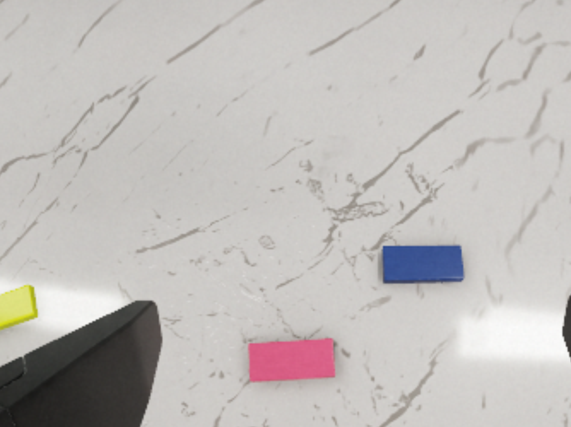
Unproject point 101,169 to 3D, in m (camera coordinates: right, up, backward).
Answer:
(-0.116, 0.028, -0.334)

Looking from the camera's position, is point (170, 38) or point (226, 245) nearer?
point (226, 245)

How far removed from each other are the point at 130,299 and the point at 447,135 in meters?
0.210

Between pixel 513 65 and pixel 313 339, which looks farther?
pixel 513 65

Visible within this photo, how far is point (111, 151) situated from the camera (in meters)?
0.339

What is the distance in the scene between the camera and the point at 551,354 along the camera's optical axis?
0.265 meters

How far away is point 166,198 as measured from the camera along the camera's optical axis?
1.053 feet

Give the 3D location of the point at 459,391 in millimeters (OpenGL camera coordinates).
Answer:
(89, -91, -262)

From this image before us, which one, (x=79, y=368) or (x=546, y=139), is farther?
(x=546, y=139)

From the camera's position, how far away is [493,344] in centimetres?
27.0

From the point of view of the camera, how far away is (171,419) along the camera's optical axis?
26.8 cm

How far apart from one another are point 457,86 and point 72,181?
0.833ft

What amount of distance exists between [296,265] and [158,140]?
121 millimetres

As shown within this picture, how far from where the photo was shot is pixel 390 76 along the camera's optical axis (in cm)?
34.5

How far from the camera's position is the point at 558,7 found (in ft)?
1.200

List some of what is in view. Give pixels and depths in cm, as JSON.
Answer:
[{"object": "blue domino", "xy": [416, 262], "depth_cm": 28.6}, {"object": "crimson domino", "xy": [281, 356], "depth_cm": 27.1}]

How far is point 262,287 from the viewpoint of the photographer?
294 mm

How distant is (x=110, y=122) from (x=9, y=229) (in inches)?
3.78
